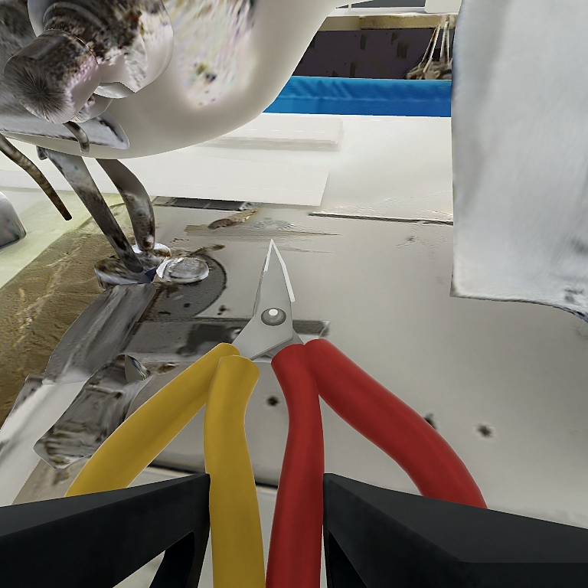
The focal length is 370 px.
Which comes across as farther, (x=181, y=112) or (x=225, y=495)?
(x=181, y=112)

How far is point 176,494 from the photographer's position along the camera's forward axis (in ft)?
0.220

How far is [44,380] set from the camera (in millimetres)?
147

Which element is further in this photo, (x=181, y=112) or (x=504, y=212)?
(x=181, y=112)

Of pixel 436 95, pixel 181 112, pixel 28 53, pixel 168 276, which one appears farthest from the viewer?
pixel 436 95

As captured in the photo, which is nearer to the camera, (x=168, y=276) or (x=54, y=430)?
(x=54, y=430)

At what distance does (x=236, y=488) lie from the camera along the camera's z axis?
8.9 cm

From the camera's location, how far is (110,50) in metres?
0.083

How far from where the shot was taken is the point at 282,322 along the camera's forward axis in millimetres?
138

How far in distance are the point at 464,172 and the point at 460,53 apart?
2.4cm

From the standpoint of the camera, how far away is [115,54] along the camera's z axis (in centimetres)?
8.4

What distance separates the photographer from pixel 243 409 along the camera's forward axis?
11.0 centimetres

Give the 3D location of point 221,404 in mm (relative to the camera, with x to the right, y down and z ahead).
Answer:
(-21, 32, 107)

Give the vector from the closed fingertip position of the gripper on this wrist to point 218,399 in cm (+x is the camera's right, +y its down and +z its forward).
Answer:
(-1.5, -2.1, 1.6)

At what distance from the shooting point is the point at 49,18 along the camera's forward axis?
0.079 metres

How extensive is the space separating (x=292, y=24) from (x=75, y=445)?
0.485 feet

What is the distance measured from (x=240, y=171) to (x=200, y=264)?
0.133 m

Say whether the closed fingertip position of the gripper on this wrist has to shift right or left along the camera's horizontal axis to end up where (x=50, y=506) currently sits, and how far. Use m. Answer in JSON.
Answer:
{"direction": "left", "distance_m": 0.022}

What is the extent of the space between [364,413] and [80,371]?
0.115m

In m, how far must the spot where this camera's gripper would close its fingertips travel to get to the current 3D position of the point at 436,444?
0.045

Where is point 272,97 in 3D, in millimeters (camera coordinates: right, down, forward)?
(-8, -72, 136)

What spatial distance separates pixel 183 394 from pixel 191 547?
0.135 feet

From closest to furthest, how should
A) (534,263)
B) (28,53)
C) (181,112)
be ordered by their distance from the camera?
(28,53) < (534,263) < (181,112)

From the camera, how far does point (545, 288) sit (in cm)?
9.7

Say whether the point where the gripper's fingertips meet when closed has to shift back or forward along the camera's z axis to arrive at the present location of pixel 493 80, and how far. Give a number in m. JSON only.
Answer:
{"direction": "back", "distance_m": 0.028}

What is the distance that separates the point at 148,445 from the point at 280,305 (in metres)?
0.068

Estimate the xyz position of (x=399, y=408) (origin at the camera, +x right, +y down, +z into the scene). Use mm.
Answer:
(29, 32, 104)
